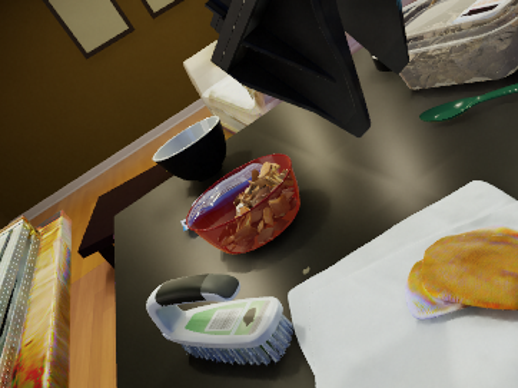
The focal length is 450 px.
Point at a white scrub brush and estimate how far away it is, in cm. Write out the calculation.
Location: (231, 330)
Edge pixels: (148, 297), (290, 339)
Size in the image = sqrt((290 - 148)^2 + (339 - 297)^2) = 148 px
Real size ≈ 10.4 cm
Depth = focal length * real size / size in the image = 450 * 10.4 / 148 = 31.6 cm
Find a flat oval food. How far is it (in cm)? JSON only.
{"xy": [452, 265], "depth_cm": 27.2}
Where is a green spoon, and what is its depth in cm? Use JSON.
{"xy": [429, 115], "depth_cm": 47.0}
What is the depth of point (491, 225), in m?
0.293
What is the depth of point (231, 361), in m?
0.317
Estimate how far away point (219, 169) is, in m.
0.684
